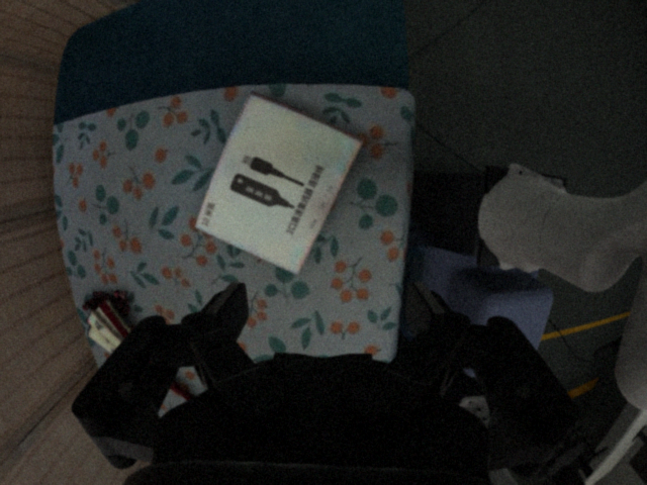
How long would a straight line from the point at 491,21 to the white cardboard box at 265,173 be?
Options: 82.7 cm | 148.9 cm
148.9 cm
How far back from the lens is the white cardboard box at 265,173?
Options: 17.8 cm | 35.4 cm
35.4 cm
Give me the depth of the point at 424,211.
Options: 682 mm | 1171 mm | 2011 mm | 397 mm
682 mm
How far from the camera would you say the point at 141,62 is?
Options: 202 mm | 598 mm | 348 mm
348 mm
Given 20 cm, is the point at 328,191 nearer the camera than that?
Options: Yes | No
No
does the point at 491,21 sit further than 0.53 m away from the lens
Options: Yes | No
Yes
